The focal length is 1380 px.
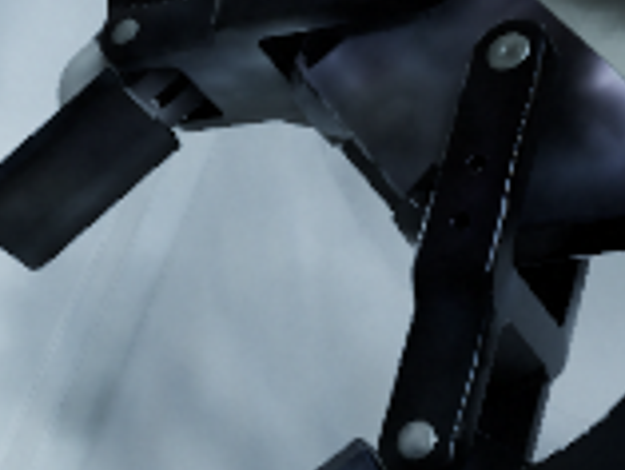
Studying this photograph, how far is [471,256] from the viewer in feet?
0.614

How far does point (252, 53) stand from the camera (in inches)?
9.24

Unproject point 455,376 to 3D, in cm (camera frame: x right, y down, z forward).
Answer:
(1.9, 1.9, 18.5)

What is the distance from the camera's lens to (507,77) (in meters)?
0.198

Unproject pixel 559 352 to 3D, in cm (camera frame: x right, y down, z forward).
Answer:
(3.6, 1.7, 20.9)

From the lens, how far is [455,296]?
0.188 m

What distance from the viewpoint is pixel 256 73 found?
0.788ft

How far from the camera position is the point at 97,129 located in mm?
246

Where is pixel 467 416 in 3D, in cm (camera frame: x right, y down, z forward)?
(2.0, 2.4, 18.2)

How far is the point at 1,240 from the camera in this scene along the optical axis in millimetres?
252

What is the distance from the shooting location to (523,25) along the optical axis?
20.1 cm

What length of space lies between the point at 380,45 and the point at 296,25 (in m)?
0.015

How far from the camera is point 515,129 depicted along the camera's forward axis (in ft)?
0.634
